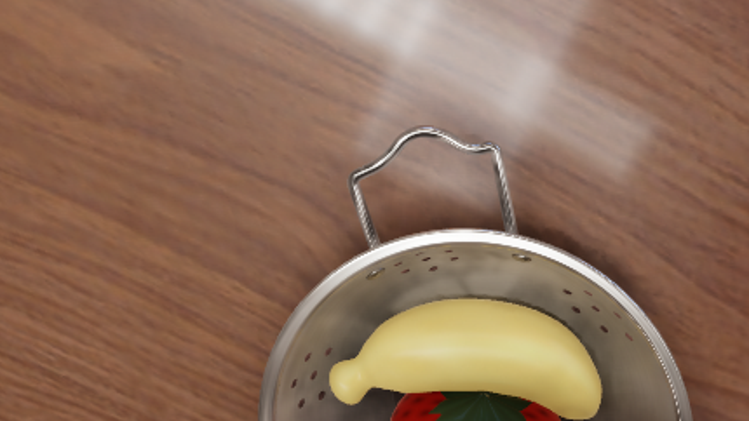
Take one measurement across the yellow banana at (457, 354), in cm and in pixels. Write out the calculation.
Actual size ≈ 5.9 cm
Edge pixels: (362, 348), (592, 363)
Size in pixels = sqrt((592 - 362)^2 + (363 - 348)^2) = 230 px
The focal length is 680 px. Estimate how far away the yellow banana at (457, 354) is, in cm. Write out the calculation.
Depth = focal length * actual size / size in pixels = 680 * 5.9 / 230 = 17.4 cm
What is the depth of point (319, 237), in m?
0.194
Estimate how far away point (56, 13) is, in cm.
18.6
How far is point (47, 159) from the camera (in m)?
0.191
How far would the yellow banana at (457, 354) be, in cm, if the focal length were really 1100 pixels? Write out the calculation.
Depth = focal length * actual size / size in pixels = 1100 * 5.9 / 230 = 28.2 cm
